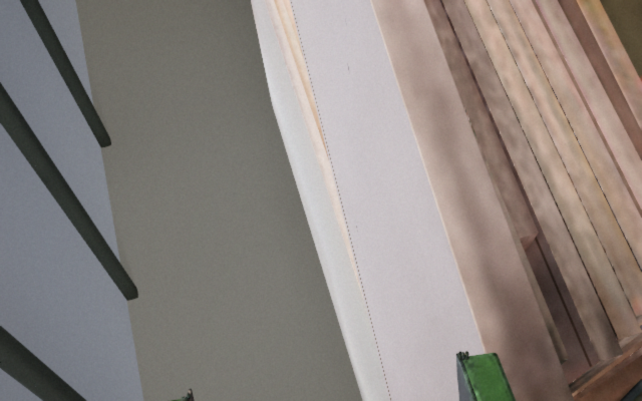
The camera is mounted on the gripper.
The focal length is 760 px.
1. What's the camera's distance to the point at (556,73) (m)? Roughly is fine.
0.63 m.
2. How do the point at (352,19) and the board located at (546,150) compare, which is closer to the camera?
The point at (352,19).
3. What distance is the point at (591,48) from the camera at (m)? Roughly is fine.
0.61 m.
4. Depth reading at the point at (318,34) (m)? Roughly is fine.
0.50 m.
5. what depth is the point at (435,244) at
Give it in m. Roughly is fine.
0.24 m.
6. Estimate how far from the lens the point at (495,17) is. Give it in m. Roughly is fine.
0.65 m.
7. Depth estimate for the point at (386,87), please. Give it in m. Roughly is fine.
0.27 m.
